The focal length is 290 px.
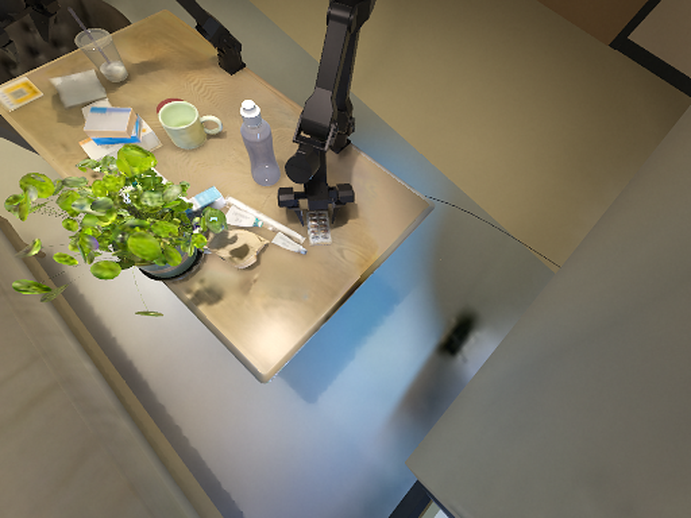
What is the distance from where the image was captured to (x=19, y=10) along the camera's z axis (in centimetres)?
58.7

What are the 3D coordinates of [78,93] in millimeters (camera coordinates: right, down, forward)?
(-790, -490, 865)

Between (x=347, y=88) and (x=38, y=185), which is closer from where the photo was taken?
(x=38, y=185)

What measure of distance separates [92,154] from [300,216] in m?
0.552

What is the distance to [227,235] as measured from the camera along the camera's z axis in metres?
0.738

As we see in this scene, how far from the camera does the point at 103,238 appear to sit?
537mm

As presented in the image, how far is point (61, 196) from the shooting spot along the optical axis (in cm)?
49.2

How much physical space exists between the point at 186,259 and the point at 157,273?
66mm

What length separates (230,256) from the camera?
0.679 metres

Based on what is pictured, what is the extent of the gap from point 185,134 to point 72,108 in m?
0.388

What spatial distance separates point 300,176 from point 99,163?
373mm

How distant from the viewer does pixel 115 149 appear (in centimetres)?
75.5

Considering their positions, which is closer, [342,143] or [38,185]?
[38,185]

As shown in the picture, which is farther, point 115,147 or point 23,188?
point 115,147

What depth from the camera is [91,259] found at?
0.458 metres

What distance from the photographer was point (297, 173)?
592 millimetres

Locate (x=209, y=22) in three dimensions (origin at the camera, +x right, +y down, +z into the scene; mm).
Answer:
(-378, -660, 813)
